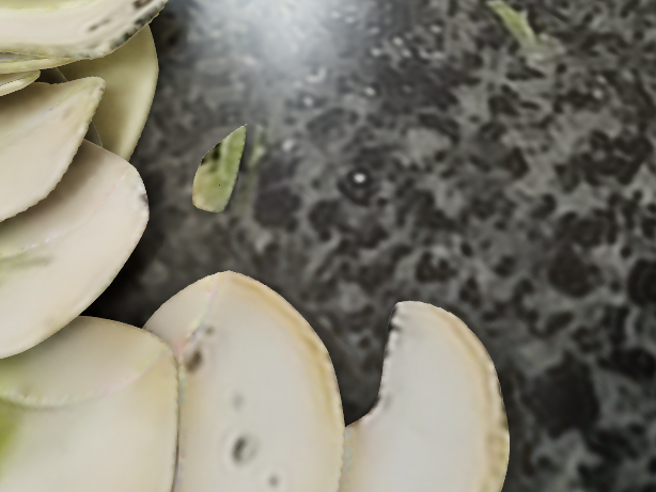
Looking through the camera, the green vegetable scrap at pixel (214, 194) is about 16 cm away.
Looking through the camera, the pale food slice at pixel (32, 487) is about 13 cm away.
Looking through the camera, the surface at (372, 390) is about 15 cm away.
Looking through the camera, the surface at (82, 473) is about 13 cm away.
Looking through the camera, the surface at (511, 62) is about 18 cm away.
